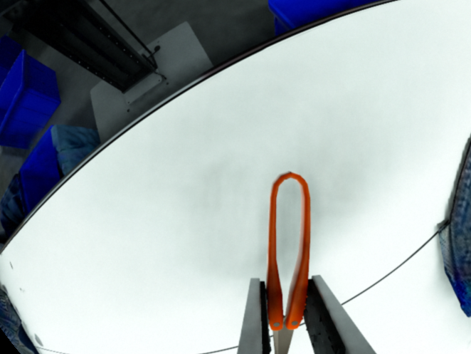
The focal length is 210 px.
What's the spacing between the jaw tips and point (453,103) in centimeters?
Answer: 17.3 centimetres
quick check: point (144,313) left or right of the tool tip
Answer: left
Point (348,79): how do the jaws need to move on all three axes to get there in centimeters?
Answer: right 4.4 centimetres, up 11.2 centimetres, forward 3.4 centimetres
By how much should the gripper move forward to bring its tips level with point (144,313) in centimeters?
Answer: 2.9 centimetres
